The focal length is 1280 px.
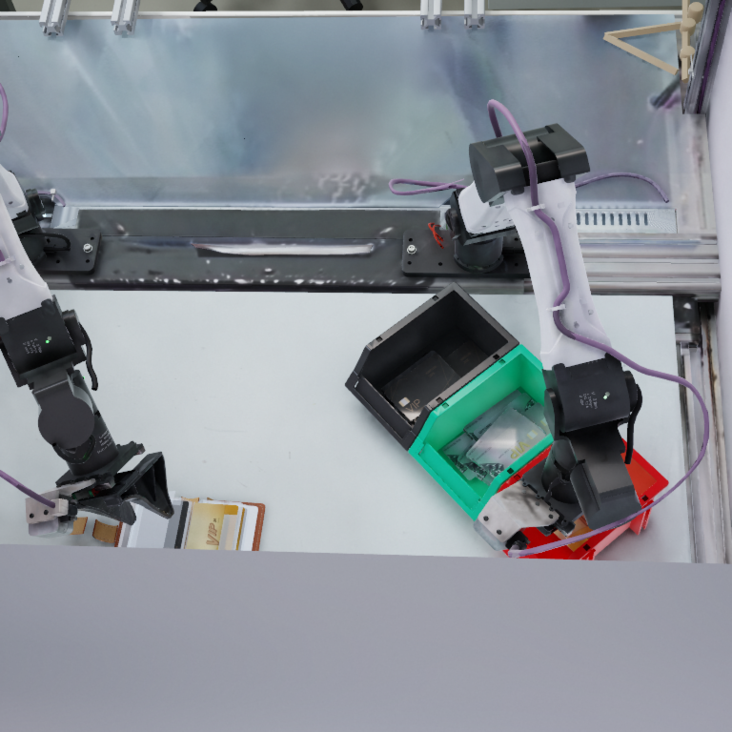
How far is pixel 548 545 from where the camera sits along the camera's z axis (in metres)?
1.262

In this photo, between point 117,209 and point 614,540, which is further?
point 117,209

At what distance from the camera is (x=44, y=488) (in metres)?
1.558

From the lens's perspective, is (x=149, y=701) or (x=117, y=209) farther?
(x=117, y=209)

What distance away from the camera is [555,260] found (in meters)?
1.226

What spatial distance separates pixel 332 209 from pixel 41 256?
0.396 metres

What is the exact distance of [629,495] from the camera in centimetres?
123.1

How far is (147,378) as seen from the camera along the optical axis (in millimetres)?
1626

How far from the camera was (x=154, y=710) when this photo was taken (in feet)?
2.323

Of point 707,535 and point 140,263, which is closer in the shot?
point 707,535

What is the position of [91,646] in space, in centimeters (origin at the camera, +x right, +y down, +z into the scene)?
(-13.2, 13.5, 61.2)

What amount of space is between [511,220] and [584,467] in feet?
1.180

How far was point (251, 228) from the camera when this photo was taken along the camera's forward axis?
173.1 cm

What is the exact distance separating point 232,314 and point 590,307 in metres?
0.585

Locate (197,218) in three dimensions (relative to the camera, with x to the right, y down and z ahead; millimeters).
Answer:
(-230, -202, 1745)

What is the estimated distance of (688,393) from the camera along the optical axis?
5.187 feet

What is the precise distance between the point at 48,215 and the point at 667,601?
1.414m
